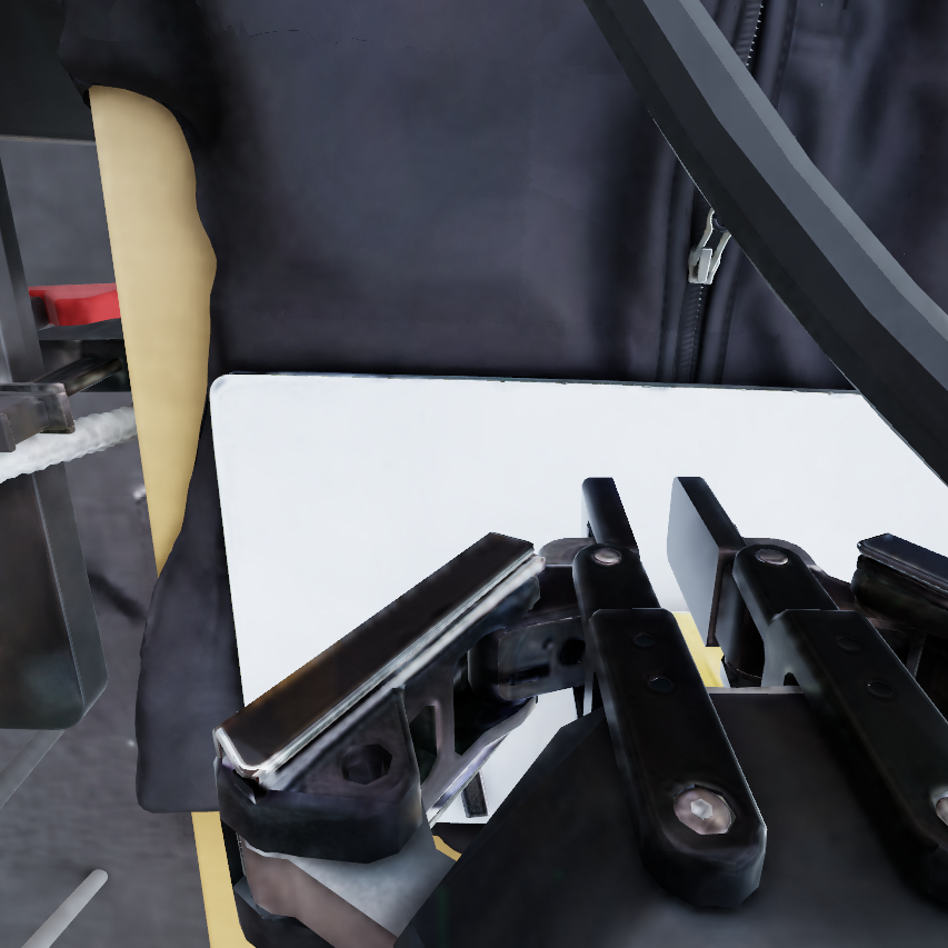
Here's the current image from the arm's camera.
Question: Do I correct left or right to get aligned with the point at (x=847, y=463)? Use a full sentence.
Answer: To bring the tool in line with the point at (x=847, y=463), nudge it right.

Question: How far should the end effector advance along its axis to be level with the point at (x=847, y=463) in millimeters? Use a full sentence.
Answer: In the gripper's forward direction, the gap from the tips to the point at (x=847, y=463) measures 79 mm.

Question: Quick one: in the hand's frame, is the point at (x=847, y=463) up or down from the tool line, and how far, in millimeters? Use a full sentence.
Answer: The up/down offset of the point at (x=847, y=463) from the tool axis, in the gripper's own frame, is 19 mm down.

